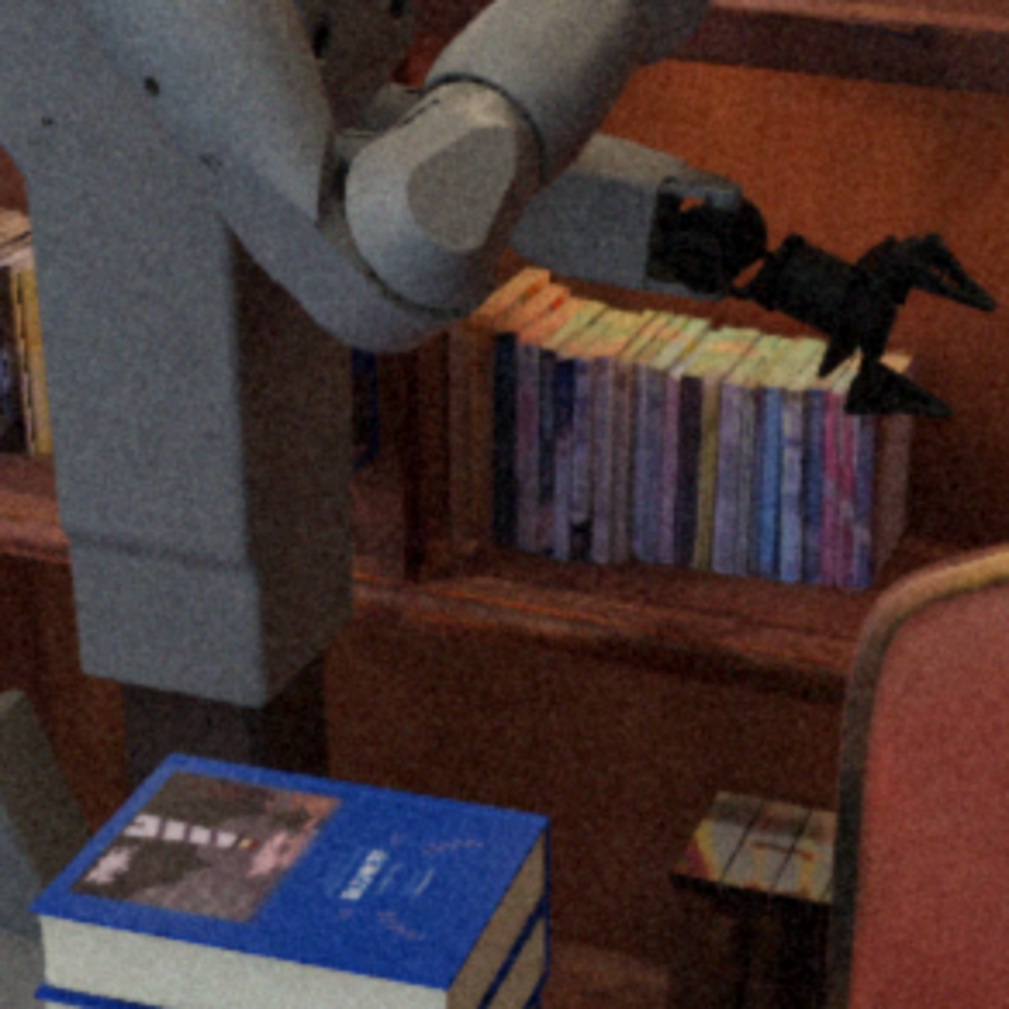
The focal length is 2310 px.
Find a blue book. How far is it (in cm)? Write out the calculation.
Position in the image: (215, 872)
Edges: (62, 871), (517, 947)
Size in pixels = √((517 − 62)² + (947 − 871)²) = 461 px
Actual size ≈ 22.6 cm
Distance = focal length × actual size / size in pixels = 2310 × 22.6 / 461 = 113.2 cm
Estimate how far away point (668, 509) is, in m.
2.231
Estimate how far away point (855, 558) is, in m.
2.211
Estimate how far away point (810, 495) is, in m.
2.185
